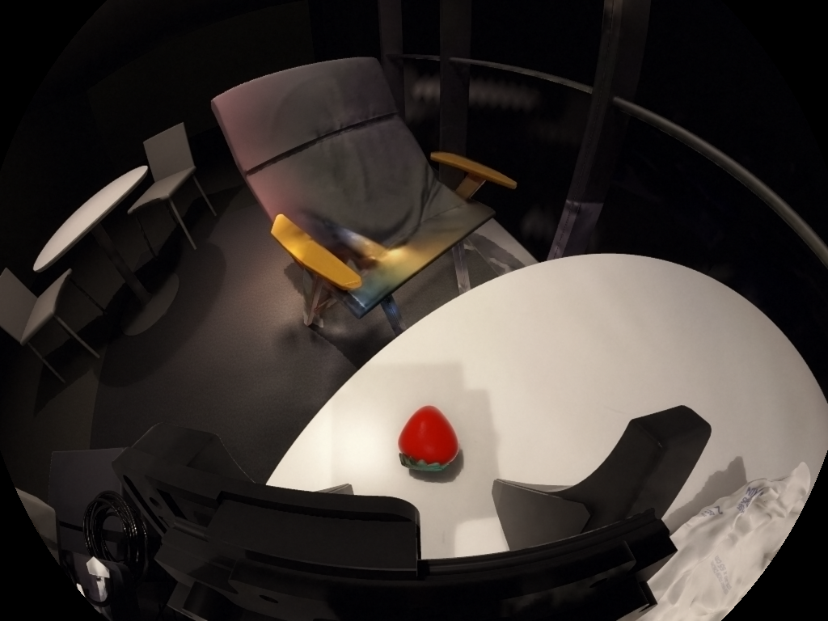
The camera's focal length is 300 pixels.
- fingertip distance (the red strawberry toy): 53 mm.
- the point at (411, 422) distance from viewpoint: 204 mm.
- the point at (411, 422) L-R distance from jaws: Left: 6 mm.
